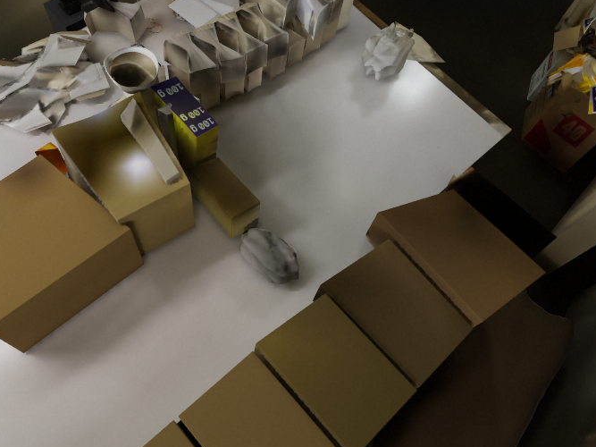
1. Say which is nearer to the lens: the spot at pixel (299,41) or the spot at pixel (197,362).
The spot at pixel (197,362).
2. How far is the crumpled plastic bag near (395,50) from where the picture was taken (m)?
1.82m.
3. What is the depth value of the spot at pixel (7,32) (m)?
2.97m.
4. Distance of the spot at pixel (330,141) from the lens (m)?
1.80m.
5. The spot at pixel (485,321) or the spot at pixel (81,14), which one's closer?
The spot at pixel (81,14).
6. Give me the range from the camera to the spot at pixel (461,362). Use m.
2.10m.
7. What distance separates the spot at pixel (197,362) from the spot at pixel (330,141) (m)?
0.84m.
